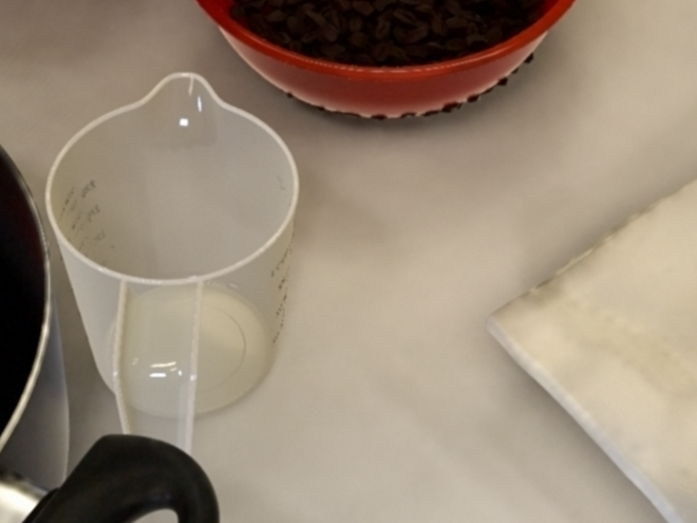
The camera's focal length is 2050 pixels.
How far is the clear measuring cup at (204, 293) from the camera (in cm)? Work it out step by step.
Real span ≈ 10.9 cm
Edge pixels: (141, 99), (240, 402)
Apparent span = √((240 - 141)² + (402 - 99)²) = 319 px
Depth = focal length × real span / apparent span = 2050 × 10.9 / 319 = 70.0 cm
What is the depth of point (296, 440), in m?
0.700
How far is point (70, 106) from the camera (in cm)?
81.2
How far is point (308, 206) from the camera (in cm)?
77.4
